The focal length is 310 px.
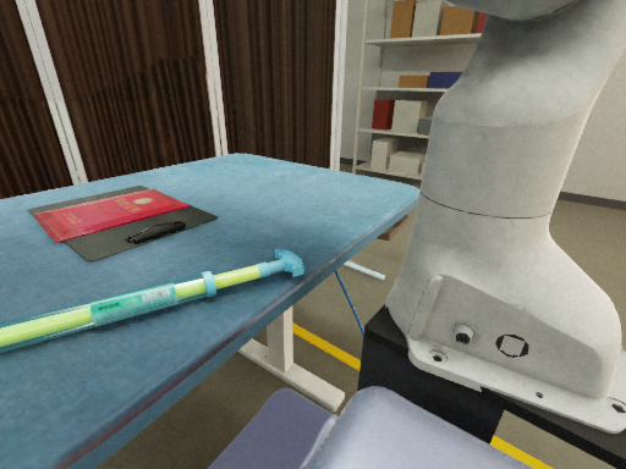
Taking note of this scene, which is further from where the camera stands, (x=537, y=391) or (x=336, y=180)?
(x=336, y=180)

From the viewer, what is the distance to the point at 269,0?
45.65 inches

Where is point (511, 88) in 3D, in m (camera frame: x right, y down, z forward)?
(0.140, -0.103, 0.222)

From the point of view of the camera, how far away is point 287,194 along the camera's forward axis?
736 millimetres

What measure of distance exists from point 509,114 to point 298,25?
1314 mm

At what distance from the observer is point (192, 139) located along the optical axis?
3.884 feet

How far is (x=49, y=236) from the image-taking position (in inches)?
20.42

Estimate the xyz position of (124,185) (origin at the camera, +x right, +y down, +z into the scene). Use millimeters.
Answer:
(-468, -123, 780)

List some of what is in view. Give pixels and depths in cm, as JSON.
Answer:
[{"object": "red certificate folder", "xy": [125, 207], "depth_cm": 61.6}, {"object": "toy hand pump", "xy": [38, 330], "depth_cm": 29.6}, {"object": "black clipboard", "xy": [127, 236], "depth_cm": 51.7}]

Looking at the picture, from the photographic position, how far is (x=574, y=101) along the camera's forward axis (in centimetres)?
21.3

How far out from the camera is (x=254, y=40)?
1.17m

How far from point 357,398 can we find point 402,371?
11.6 centimetres

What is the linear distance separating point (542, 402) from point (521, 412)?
0.02 m

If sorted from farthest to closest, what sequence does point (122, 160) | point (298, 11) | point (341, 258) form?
point (298, 11) → point (122, 160) → point (341, 258)

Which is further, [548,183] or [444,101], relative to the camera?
[444,101]

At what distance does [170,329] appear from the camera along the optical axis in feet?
1.08

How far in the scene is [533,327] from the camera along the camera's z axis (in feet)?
0.81

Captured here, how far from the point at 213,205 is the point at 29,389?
1.450 feet
